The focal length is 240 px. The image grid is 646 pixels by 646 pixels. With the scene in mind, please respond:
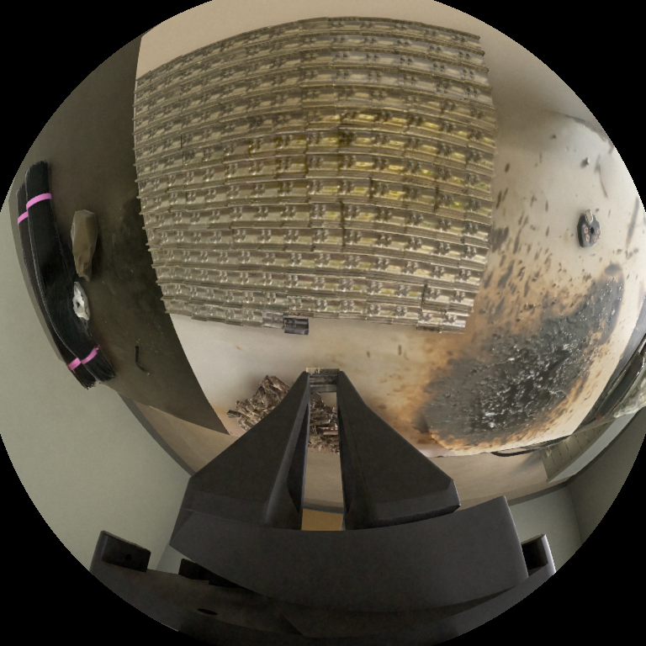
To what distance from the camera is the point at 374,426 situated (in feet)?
0.199

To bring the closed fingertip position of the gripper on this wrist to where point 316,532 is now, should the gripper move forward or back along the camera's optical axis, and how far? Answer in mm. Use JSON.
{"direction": "back", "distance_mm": 81}

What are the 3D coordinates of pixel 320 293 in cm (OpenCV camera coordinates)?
(-0.1, -1.7, 13.2)

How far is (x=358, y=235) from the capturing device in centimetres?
11.1

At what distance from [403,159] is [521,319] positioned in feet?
0.395

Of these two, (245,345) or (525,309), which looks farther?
(245,345)

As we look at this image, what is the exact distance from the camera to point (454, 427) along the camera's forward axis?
0.573ft

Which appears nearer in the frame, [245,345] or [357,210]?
[357,210]

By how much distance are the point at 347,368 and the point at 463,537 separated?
0.440 ft

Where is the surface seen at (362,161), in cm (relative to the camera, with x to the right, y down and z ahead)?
(1.9, -7.7, 9.2)

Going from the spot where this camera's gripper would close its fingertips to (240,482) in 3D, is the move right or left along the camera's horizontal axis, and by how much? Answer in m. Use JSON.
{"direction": "left", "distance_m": 0.017}

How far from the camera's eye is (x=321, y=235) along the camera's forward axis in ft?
0.378

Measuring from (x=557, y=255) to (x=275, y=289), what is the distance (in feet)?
0.586

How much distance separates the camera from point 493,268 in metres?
0.105

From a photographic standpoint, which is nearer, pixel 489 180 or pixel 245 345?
pixel 489 180

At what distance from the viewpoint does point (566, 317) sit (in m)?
0.104

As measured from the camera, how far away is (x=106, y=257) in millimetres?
182

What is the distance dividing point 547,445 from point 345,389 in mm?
386

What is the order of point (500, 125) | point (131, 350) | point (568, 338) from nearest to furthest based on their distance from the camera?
point (500, 125)
point (568, 338)
point (131, 350)

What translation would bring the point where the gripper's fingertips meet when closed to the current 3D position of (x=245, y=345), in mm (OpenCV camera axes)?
(-57, -11, 55)

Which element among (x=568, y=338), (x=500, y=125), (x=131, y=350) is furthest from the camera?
(x=131, y=350)

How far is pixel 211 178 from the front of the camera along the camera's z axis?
10.5 cm

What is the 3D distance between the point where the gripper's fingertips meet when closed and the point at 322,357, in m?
0.047

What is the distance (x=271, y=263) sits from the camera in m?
0.128

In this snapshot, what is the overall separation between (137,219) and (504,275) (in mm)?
286

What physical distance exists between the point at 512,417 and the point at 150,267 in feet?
1.220

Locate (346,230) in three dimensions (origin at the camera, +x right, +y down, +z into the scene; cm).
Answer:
(1.2, -4.7, 11.2)
